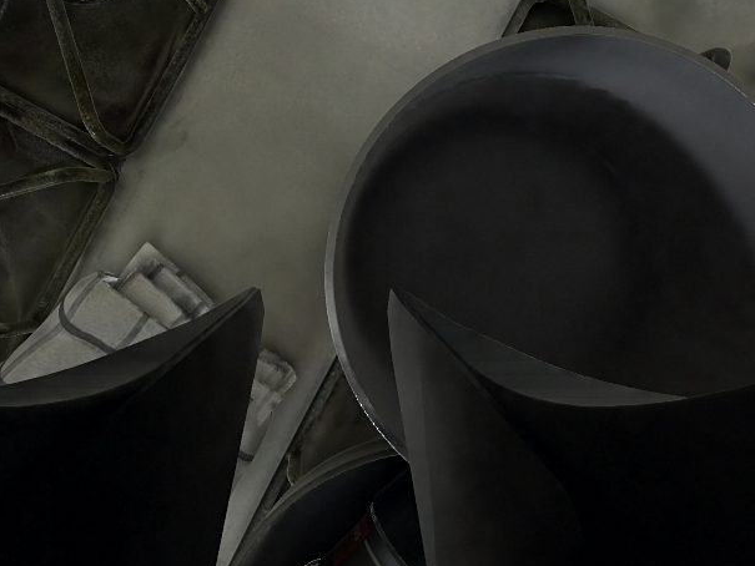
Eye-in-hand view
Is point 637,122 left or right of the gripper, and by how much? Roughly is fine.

Looks like 13 centimeters to the right.

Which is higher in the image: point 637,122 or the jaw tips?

Point 637,122 is higher in the image.

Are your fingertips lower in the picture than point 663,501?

No.

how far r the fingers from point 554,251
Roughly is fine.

15 centimeters in a straight line.

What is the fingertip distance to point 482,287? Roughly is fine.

Around 13 centimeters to point 482,287.

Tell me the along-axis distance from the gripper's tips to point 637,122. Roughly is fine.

About 9 centimeters along the axis.

